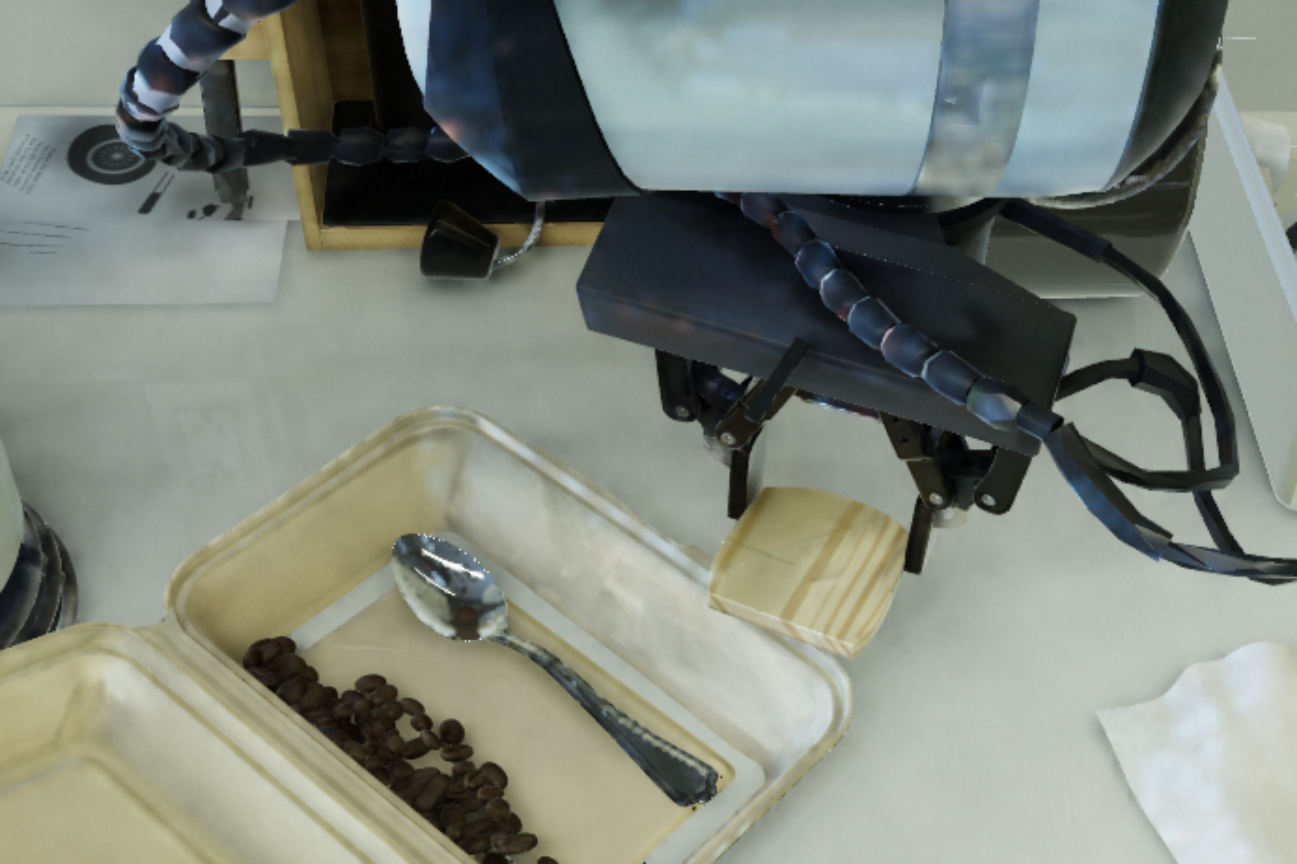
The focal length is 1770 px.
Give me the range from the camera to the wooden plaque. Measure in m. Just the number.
0.631
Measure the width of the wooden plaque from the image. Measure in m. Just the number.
0.065
